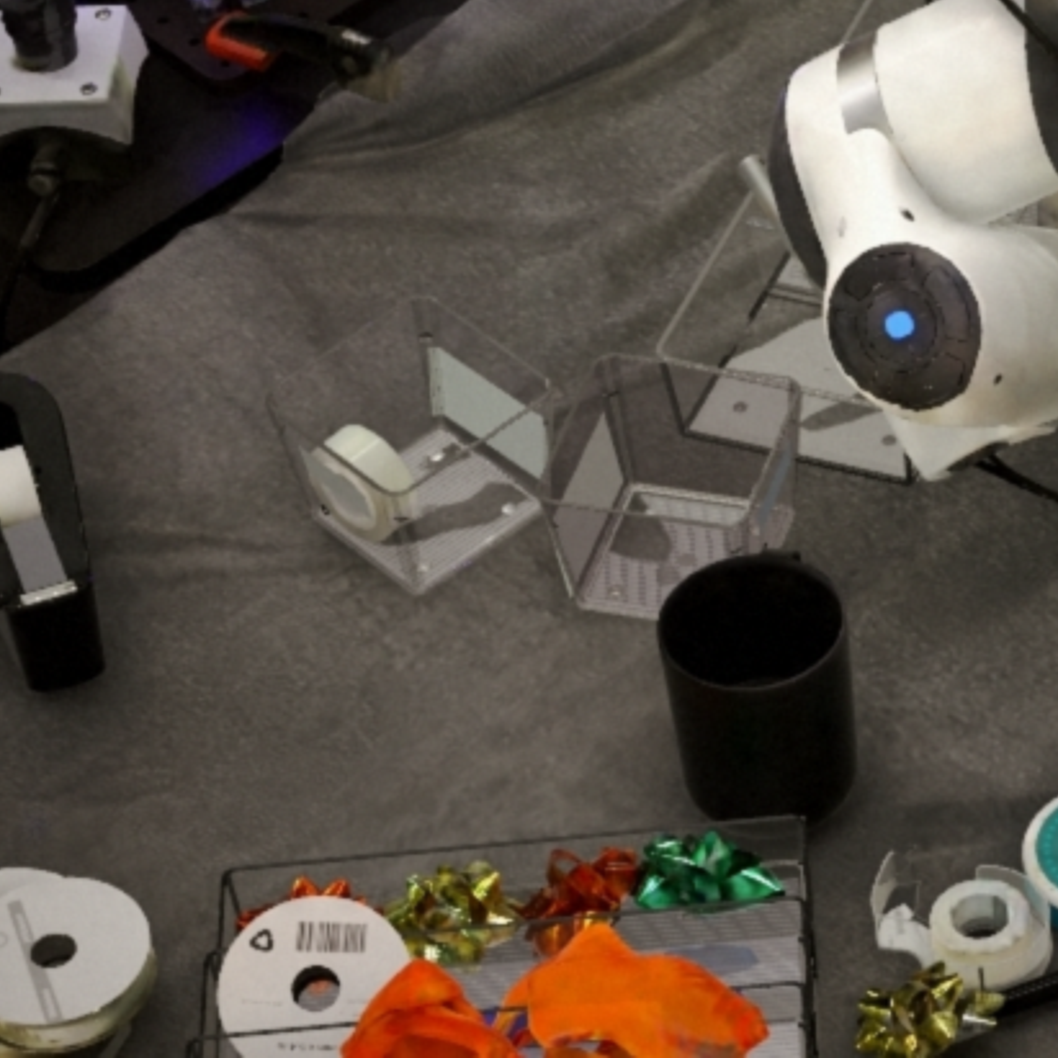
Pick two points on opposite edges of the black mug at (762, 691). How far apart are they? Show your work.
Actual span ≈ 7.9 cm
Edges: (669, 699), (851, 684)
Span in pixels = sqrt((851 - 669)^2 + (699 - 684)^2) = 183 px
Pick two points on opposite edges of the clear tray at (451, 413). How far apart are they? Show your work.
Actual span ≈ 13.0 cm
Edges: (311, 517), (531, 365)
Span in pixels = sqrt((531 - 311)^2 + (517 - 365)^2) = 267 px
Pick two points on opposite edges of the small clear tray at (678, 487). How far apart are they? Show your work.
Actual span ≈ 11.9 cm
Edges: (647, 620), (683, 362)
Span in pixels = sqrt((683 - 647)^2 + (620 - 362)^2) = 260 px
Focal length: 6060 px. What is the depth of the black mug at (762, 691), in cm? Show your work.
Distance = focal length * actual span / span in pixels = 6060 * 7.9 / 183 = 261.6 cm
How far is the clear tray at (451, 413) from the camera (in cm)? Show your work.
Distance = focal length * actual span / span in pixels = 6060 * 13.0 / 267 = 295.1 cm
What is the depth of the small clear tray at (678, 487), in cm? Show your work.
Distance = focal length * actual span / span in pixels = 6060 * 11.9 / 260 = 277.4 cm
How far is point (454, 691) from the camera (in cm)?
274.0
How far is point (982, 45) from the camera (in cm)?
255.6
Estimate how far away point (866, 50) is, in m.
2.59
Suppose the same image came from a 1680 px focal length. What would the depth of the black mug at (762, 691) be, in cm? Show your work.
Distance = focal length * actual span / span in pixels = 1680 * 7.9 / 183 = 72.5 cm
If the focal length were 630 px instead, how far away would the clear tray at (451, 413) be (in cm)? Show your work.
Distance = focal length * actual span / span in pixels = 630 * 13.0 / 267 = 30.7 cm
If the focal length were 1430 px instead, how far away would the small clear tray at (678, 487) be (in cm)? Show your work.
Distance = focal length * actual span / span in pixels = 1430 * 11.9 / 260 = 65.5 cm
